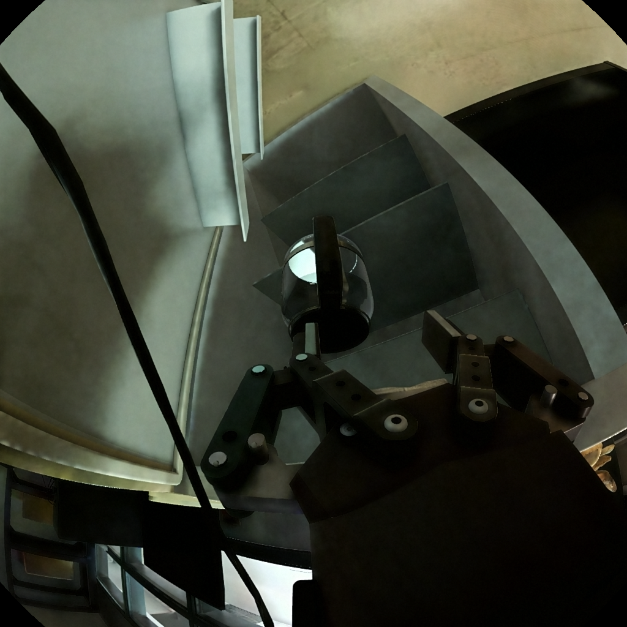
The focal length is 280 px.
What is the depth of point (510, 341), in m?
0.110
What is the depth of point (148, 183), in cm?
24.7
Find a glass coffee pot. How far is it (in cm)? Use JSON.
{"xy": [337, 304], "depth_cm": 35.0}
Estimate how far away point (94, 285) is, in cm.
17.4
